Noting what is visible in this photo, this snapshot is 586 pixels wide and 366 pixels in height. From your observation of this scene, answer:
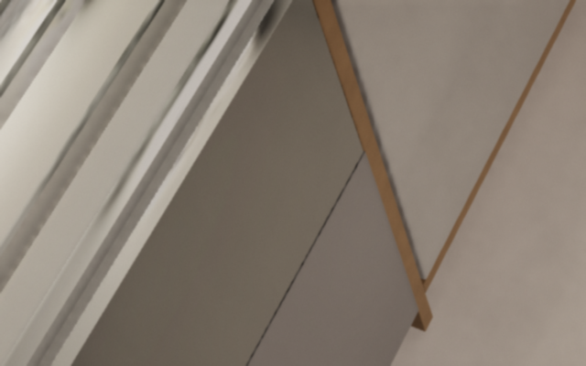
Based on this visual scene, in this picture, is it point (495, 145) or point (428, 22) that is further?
point (495, 145)

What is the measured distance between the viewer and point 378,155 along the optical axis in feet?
2.390

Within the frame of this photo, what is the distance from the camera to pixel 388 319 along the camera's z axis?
2.669 feet

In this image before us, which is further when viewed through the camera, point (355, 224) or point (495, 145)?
point (495, 145)

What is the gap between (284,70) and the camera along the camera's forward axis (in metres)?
0.609

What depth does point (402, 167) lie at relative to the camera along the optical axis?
75.9 cm

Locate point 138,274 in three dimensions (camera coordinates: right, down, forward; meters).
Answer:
(-0.054, 0.032, 0.558)

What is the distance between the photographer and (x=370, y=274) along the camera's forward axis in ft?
2.517

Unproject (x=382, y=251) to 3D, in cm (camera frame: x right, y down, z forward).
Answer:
(4.3, 3.3, 77.2)

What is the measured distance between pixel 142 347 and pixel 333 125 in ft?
0.464

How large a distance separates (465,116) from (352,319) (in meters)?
0.126

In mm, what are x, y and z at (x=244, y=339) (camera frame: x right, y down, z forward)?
(-20, 64, 660)

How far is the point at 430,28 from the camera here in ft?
2.402

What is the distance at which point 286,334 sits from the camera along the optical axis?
698 millimetres

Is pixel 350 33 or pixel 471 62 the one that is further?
pixel 471 62

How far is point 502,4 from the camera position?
810 mm

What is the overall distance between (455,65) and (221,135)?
22.7cm

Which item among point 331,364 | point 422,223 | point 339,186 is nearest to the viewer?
point 339,186

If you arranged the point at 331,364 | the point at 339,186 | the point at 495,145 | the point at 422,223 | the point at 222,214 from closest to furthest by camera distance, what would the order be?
the point at 222,214
the point at 339,186
the point at 331,364
the point at 422,223
the point at 495,145

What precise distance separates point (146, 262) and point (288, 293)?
135 millimetres

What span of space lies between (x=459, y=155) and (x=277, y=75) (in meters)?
0.241

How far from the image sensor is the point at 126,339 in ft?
1.859
